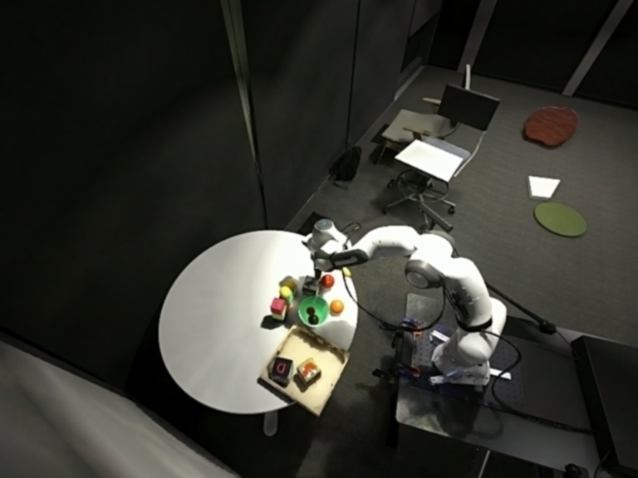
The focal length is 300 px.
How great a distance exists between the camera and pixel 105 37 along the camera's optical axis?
103.7cm

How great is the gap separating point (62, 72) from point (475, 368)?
5.904ft

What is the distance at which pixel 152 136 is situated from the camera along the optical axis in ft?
4.385

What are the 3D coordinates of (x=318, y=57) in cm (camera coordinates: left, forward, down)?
(0.3, 220.3, -131.9)

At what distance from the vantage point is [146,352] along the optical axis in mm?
1908

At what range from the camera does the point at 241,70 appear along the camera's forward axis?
1.648 metres

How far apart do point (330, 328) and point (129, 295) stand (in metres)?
1.070

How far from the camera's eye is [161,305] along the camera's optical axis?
6.062 ft

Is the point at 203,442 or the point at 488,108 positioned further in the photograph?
the point at 488,108

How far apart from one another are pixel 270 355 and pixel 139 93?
1242mm

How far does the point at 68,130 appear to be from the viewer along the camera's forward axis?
3.470 ft

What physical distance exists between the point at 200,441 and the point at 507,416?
1.651 metres

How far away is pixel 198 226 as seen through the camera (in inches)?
72.27

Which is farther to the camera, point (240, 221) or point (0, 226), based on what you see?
point (240, 221)

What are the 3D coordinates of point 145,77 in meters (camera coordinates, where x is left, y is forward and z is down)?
(0.690, 1.207, -0.644)

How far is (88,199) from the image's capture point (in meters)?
1.213

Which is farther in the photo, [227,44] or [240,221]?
[240,221]
